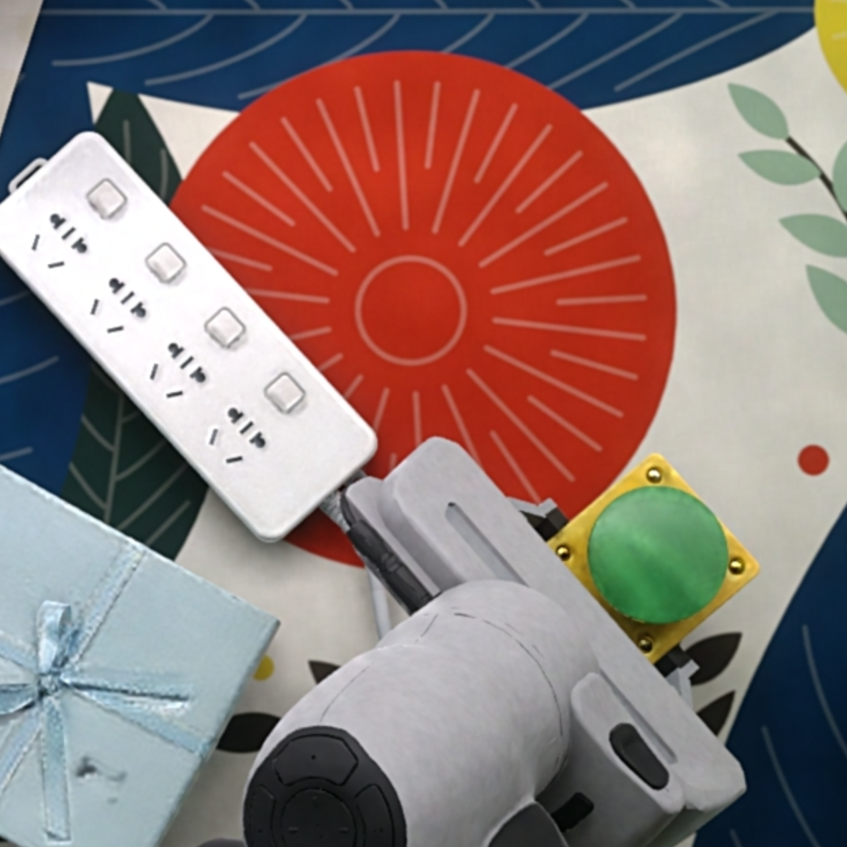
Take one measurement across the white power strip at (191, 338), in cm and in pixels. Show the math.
Physical size: about 7.3 cm
Edge pixels: (129, 396), (244, 291)
Size in the image = sqrt((244 - 129)^2 + (396 - 291)^2) = 156 px
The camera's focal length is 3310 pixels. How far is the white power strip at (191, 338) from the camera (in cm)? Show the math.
Depth = focal length * physical size / size in the image = 3310 * 7.3 / 156 = 154.9 cm
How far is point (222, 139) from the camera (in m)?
1.60
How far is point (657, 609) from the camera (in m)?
1.44
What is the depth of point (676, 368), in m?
1.58
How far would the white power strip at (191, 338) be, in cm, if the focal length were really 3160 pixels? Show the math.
Depth = focal length * physical size / size in the image = 3160 * 7.3 / 156 = 147.9 cm
